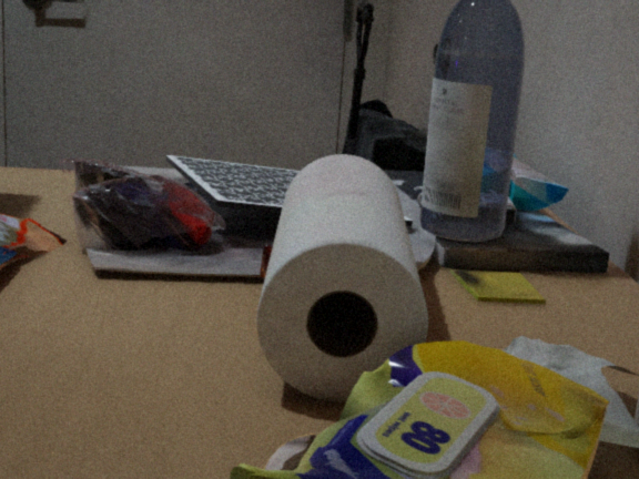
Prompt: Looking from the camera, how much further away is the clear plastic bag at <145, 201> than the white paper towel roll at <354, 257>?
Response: ~291 mm

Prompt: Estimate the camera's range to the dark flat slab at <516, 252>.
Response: ~892 mm

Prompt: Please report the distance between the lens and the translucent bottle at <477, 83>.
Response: ~862 mm

